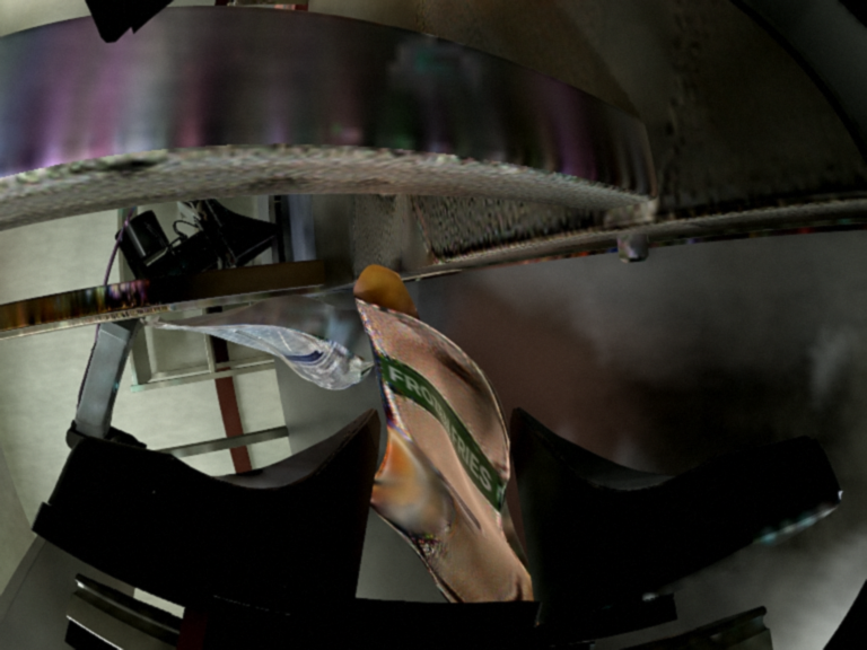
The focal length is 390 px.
left or right from the gripper to pixel 404,22: left
hand lateral shift for pixel 364,349: 2.6 inches left
lateral correction for pixel 616,97: 2.0 inches right
pixel 364,349 along-axis offset from fingertips: 5.3 inches
pixel 404,22 forward separation from the gripper tips along the approach axis: 6.9 inches
remaining gripper advance to pixel 616,97: 1.3 inches
